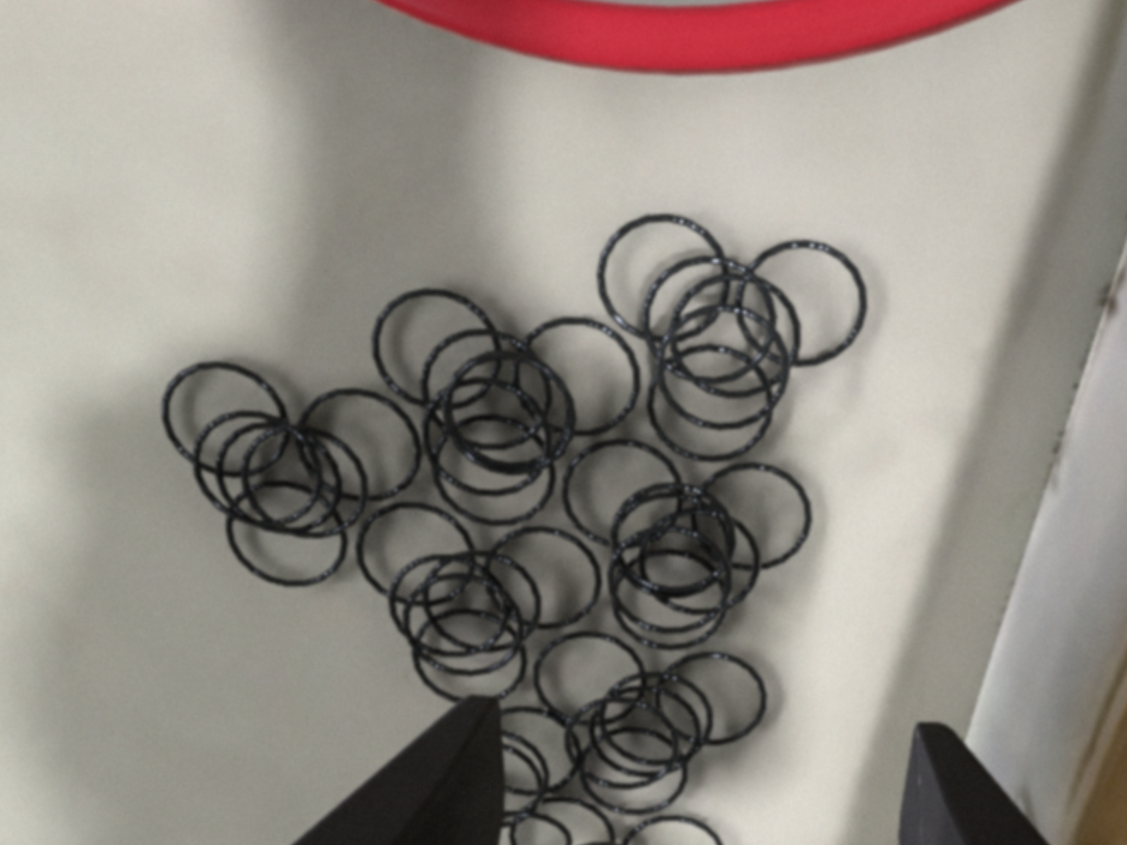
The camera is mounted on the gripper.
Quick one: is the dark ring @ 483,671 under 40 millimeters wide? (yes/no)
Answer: yes
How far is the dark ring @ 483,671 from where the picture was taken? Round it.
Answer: 19 centimeters
